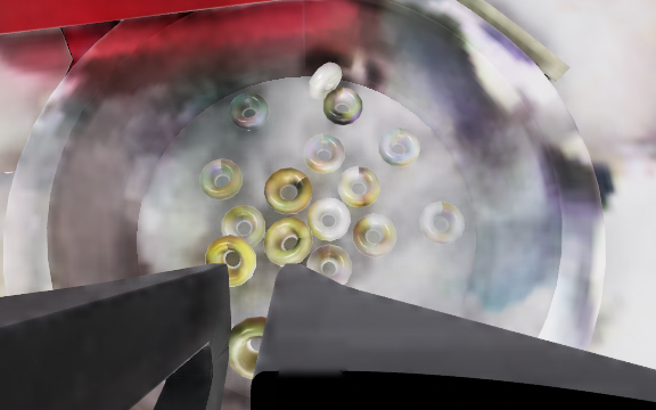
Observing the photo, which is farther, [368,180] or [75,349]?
[368,180]

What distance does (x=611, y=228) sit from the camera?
91mm

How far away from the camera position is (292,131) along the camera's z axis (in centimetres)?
11.6

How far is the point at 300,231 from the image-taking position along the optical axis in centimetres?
10.2

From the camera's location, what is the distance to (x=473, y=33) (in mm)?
100

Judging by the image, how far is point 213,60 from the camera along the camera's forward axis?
11.2cm

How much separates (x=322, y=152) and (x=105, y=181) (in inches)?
1.96

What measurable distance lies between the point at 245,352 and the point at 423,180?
0.058 meters

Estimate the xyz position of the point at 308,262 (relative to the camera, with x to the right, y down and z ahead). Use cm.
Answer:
(-0.4, 1.2, 10.4)

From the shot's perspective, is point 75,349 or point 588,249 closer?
point 75,349

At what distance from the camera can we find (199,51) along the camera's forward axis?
108mm

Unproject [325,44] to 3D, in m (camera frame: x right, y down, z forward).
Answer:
(-0.001, -0.040, 0.116)

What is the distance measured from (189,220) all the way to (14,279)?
0.121ft

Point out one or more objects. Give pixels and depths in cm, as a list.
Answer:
- glossy ring (277, 229): 10.4 cm
- thin beige rod (473, 1): 10.0 cm

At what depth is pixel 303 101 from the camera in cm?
11.9

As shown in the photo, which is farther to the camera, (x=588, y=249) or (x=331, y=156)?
(x=331, y=156)

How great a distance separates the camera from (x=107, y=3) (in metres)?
0.090

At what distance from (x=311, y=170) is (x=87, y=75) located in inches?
2.06
